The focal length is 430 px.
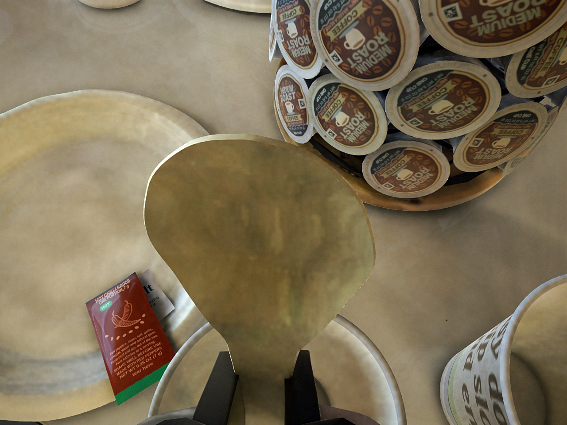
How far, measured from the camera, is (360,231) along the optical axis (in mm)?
61

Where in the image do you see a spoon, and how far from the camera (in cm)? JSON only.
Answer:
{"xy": [312, 241], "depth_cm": 7.2}

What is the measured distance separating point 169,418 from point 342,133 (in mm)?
186

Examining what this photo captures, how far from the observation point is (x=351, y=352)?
0.567 ft

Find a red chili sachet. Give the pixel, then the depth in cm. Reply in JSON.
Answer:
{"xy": [138, 356], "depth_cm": 23.8}

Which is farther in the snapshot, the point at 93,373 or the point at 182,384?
the point at 93,373

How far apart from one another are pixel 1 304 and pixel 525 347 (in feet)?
1.056

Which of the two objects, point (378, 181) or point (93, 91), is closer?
point (378, 181)

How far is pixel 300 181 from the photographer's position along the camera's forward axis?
0.194 feet

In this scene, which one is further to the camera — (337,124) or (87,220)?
(87,220)

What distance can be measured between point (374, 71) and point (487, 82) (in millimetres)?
50

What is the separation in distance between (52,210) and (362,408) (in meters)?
0.245

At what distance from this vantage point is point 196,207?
6.8 centimetres

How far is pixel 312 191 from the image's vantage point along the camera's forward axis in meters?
0.060

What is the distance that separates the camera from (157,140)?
317 millimetres

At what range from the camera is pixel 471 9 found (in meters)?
0.144

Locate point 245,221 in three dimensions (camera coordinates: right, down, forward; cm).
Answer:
(-0.6, 0.1, 7.2)

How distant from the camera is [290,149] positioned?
0.051 m

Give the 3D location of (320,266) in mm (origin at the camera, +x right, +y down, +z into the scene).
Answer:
(7, 10, 75)
